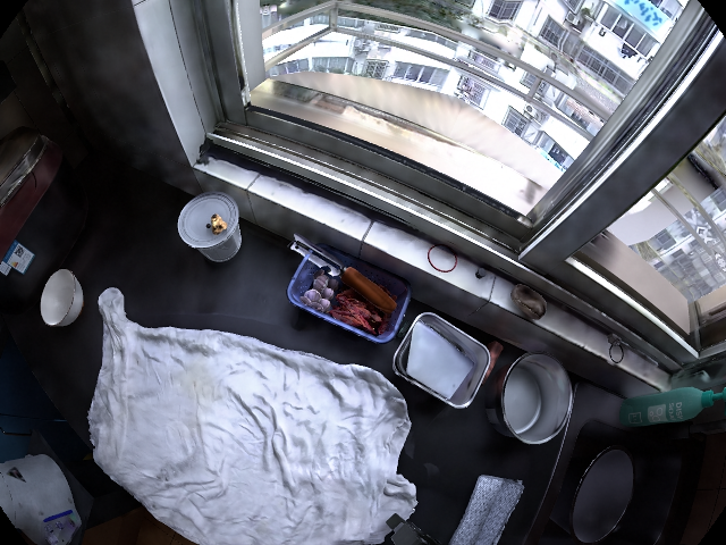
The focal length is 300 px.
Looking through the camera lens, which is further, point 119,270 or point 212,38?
point 119,270

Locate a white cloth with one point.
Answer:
[324,450]

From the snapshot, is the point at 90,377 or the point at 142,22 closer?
the point at 142,22

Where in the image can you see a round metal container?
[534,385]

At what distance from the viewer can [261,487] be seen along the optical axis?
325mm

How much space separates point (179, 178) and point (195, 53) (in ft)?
0.825

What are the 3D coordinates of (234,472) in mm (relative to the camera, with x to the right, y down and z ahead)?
(-183, 285, 328)

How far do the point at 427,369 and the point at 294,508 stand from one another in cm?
27.8

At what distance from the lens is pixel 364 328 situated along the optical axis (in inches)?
16.67

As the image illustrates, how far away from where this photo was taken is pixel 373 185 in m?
0.398

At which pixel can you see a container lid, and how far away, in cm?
[211,202], 40.9 cm

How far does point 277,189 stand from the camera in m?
0.415

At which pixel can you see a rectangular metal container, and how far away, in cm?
(462, 397), 38.2 cm

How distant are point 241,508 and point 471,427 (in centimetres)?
36.6

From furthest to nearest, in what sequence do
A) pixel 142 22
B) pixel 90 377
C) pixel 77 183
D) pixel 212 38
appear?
pixel 77 183
pixel 90 377
pixel 212 38
pixel 142 22

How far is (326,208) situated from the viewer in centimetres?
41.0

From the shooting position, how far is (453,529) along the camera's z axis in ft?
1.054

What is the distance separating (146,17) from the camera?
0.185 m

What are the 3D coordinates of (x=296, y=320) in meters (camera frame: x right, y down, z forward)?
(-0.100, 0.073, 0.437)

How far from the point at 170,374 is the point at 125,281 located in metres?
0.203

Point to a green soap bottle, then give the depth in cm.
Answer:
(665, 410), 29.6 cm

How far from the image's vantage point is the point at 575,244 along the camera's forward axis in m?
0.299

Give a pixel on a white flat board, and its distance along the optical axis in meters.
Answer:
[444,360], 0.396 meters
